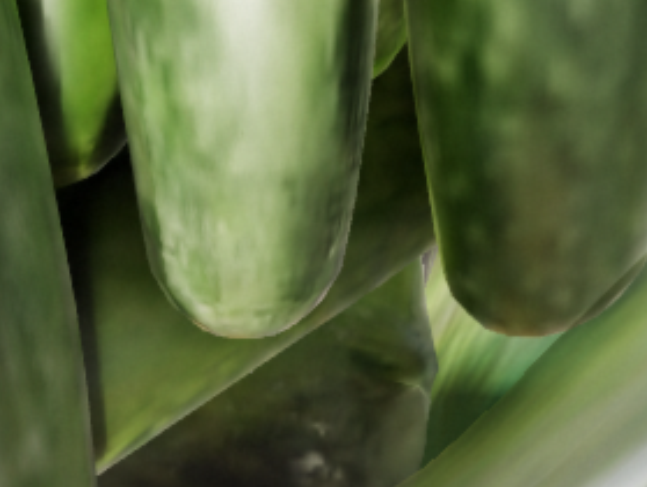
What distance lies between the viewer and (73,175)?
0.180 meters

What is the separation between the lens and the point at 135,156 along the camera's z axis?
163 mm

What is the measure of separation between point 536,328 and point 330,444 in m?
0.114

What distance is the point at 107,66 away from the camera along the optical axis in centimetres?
17.1

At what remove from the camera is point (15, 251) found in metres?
0.137

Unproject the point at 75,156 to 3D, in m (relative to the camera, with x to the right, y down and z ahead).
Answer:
(-0.033, -0.012, 0.177)

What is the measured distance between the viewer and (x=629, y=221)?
16.5cm

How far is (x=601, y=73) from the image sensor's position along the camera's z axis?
150 mm

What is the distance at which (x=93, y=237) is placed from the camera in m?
0.182

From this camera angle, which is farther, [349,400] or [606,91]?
[349,400]

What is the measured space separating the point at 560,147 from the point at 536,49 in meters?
0.013

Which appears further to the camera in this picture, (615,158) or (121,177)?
(121,177)

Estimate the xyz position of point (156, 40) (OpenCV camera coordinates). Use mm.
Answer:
(-19, -23, 150)

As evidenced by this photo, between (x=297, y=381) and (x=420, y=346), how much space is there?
3.7cm

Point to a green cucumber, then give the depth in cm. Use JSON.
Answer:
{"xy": [219, 5], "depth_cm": 14.5}

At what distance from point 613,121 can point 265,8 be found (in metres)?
0.042

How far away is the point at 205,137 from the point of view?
15.4 cm

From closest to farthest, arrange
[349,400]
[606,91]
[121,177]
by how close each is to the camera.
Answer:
[606,91], [121,177], [349,400]
